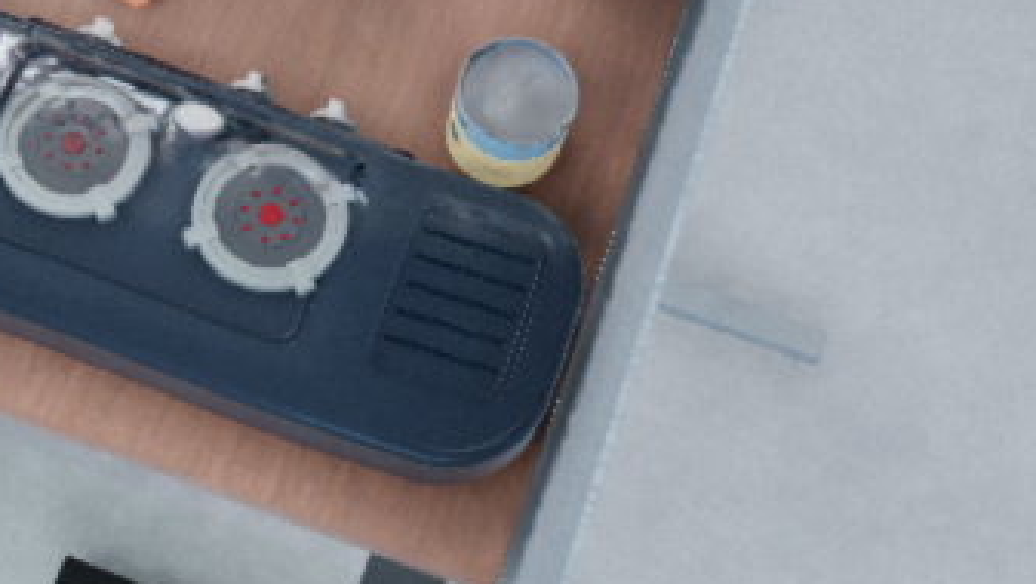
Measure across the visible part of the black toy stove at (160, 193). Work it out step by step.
True size ≈ 16.7 cm
Endpoints: (98, 368), (203, 77)
Apparent size = √((203 − 98)² + (368 − 77)²) = 309 px
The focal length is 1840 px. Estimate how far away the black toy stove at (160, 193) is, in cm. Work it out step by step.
Distance = focal length × true size / apparent size = 1840 × 16.7 / 309 = 99.4 cm
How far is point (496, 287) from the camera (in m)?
0.957
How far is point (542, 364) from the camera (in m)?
0.939
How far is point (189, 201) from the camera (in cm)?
96.5
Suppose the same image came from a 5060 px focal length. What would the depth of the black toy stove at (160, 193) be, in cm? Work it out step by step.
Distance = focal length × true size / apparent size = 5060 × 16.7 / 309 = 273.5 cm
